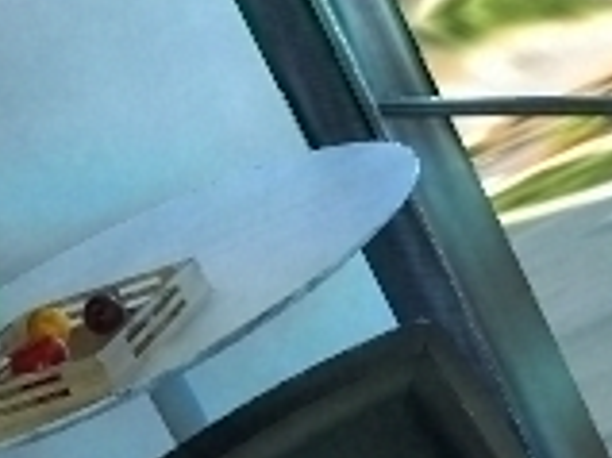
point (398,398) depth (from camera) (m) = 2.41
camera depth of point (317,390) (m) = 2.40
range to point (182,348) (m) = 2.71
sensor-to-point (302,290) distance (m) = 2.72
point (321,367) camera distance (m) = 2.40
